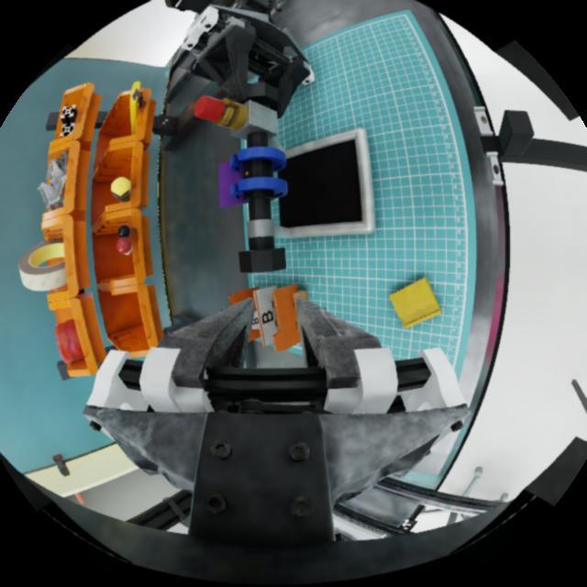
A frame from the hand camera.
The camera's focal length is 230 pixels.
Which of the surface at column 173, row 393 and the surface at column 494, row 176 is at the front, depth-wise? surface at column 173, row 393
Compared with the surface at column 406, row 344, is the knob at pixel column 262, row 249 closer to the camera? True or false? true
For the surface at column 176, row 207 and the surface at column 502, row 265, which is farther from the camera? surface at column 176, row 207
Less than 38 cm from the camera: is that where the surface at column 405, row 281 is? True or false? true
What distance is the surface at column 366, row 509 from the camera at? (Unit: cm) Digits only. 29.3
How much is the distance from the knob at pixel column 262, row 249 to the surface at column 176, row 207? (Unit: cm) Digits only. 45.2
